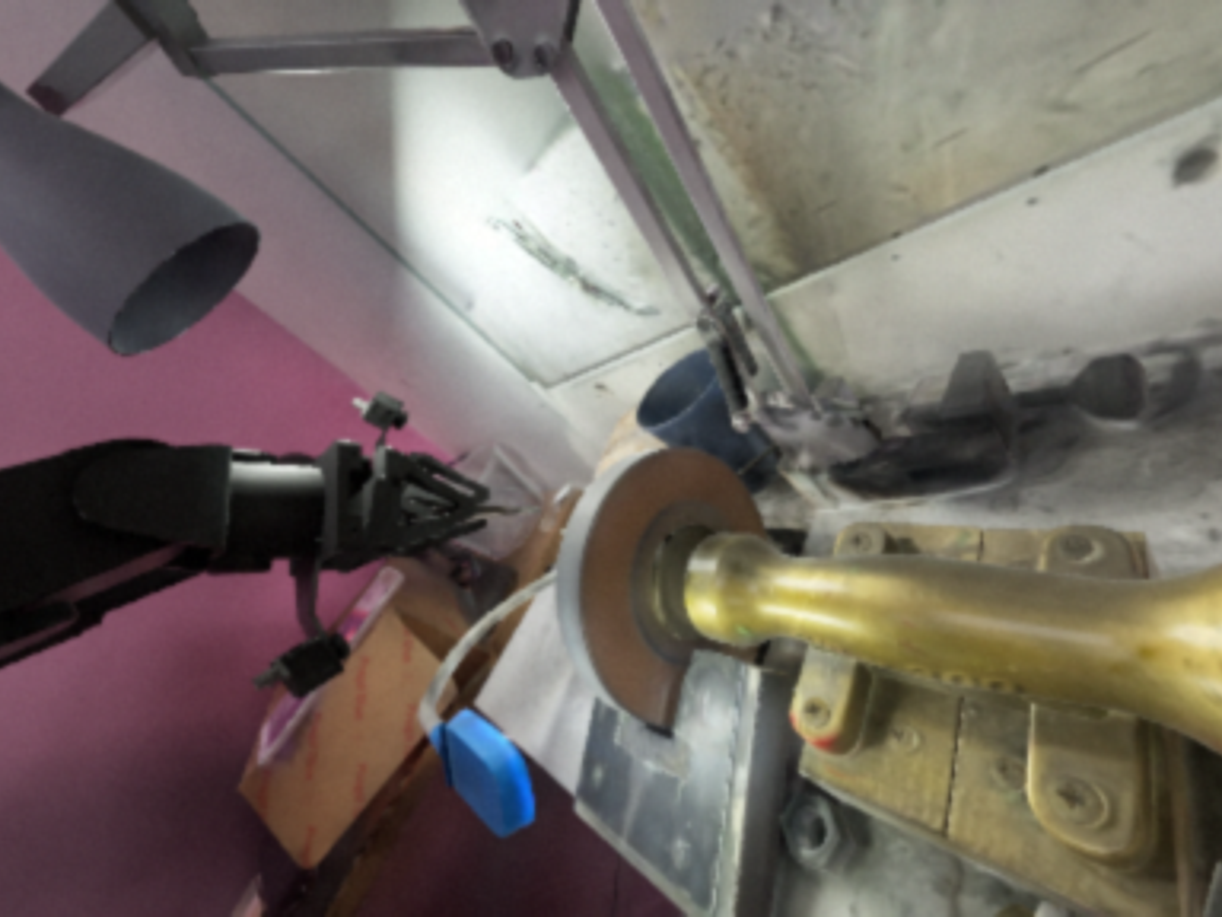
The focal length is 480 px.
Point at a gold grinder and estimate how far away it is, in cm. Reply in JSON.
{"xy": [1023, 721], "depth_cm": 16.0}
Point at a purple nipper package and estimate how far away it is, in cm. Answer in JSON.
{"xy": [393, 584], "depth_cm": 51.6}
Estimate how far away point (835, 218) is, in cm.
26.7
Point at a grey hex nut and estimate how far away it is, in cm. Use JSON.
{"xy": [835, 819], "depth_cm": 19.7}
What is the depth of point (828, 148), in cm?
24.1
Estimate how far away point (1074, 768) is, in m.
0.137
